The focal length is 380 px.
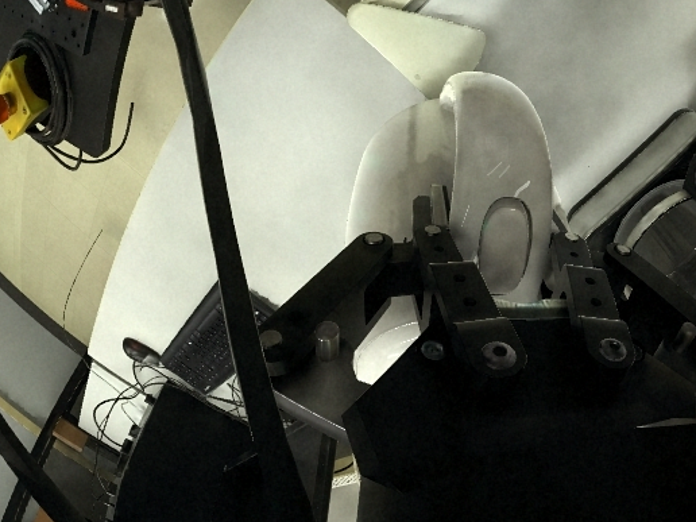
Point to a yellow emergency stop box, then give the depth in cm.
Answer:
[24,92], 31.2 cm

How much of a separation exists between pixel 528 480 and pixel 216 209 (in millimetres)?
61

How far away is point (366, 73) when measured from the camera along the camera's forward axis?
41.6 cm

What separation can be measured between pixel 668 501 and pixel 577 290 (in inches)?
2.62

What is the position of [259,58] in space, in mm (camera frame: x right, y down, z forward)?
(-117, -246, 420)

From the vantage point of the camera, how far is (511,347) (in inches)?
2.70

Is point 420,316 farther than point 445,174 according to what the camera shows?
No

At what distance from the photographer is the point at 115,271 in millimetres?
734

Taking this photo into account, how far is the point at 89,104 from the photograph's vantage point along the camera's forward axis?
37.8 centimetres

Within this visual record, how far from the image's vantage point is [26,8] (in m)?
0.285

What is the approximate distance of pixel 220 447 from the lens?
984 millimetres

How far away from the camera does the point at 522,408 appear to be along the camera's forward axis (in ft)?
0.216

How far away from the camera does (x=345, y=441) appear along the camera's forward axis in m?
0.082

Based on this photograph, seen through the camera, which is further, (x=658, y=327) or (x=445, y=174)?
(x=445, y=174)

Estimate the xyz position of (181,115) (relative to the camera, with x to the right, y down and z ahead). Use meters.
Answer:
(-0.244, -0.198, 0.484)

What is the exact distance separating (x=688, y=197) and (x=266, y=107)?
1.589ft

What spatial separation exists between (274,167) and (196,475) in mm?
866

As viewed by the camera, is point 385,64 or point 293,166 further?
point 293,166
